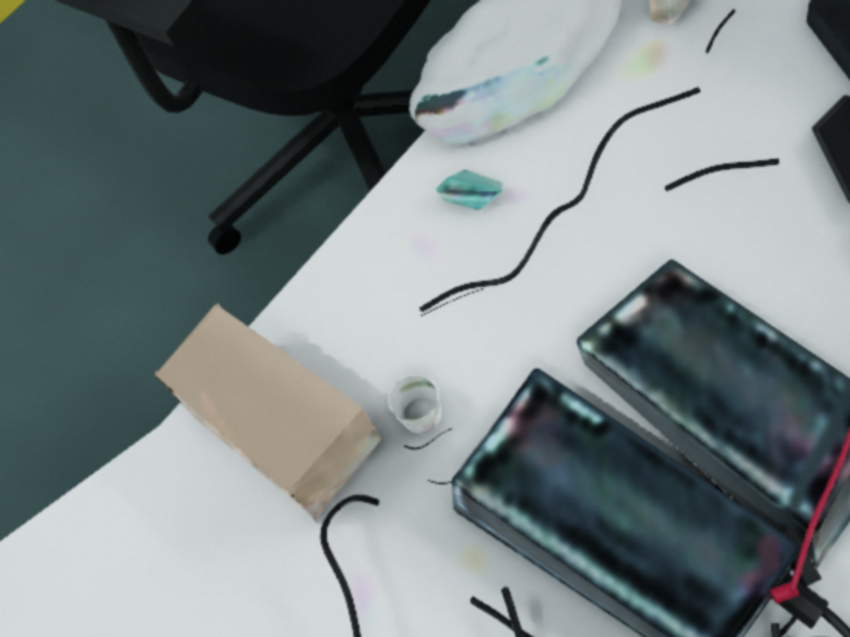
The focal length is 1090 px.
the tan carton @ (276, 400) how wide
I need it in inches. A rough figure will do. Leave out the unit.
4
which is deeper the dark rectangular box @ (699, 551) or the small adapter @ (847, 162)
small adapter
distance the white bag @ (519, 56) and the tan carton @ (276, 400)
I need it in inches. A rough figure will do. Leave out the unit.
17
